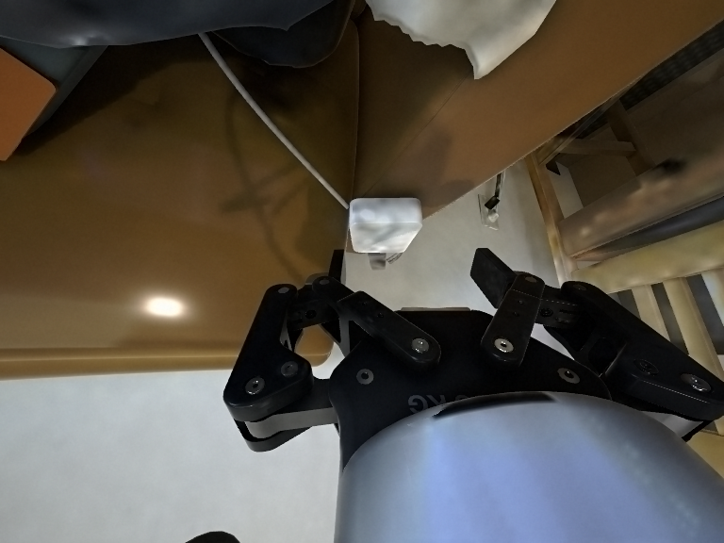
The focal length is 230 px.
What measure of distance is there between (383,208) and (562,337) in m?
0.166

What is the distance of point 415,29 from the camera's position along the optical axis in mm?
108

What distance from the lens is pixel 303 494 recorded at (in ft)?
1.031

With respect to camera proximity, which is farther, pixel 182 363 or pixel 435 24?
pixel 182 363

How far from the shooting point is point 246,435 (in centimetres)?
7.3

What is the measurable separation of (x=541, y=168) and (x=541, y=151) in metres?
0.047

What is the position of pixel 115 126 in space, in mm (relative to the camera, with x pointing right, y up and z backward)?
(-163, 95, -154)

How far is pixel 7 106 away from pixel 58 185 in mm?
44

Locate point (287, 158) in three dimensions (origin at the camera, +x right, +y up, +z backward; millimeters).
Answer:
(-67, 102, -211)

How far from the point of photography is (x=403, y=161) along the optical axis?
0.195m

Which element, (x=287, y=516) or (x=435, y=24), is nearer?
(x=435, y=24)

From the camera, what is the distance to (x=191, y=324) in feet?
0.626

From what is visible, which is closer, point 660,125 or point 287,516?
point 287,516

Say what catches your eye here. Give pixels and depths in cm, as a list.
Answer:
- white power adapter (374, 225): 22.5 cm

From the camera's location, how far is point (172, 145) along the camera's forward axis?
16.8 centimetres

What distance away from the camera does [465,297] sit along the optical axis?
0.559 meters

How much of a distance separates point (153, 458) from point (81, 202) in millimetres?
290

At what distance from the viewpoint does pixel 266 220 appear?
203 millimetres
